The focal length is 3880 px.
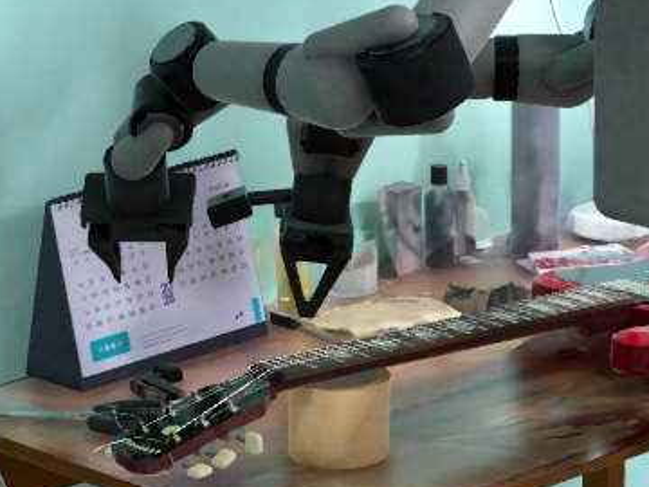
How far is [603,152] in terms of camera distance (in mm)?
3525

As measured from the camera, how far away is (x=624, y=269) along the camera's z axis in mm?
3903

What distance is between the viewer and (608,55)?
349.6 cm

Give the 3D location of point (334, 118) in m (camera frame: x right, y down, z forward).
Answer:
(0.008, -0.104, 3.235)

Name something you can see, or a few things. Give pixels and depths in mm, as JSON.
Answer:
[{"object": "tall spray can", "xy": [538, 166], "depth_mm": 4122}, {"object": "grey carton", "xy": [402, 233], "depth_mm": 4077}, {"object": "black-capped bottle", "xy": [446, 249], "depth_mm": 4109}]

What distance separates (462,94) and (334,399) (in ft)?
1.315

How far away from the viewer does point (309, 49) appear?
3.240m

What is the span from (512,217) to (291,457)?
2.297ft

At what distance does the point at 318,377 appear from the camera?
3479 mm

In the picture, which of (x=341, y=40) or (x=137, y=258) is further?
(x=137, y=258)

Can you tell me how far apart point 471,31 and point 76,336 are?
0.654 metres

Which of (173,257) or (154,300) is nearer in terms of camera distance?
(173,257)

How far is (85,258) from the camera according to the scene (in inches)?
146.88

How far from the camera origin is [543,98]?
3711mm

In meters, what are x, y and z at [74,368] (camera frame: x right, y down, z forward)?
(-0.240, 0.120, 3.725)

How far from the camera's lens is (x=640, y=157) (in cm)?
349.3

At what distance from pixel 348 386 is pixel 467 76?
18.11 inches

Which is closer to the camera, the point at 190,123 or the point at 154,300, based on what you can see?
the point at 190,123
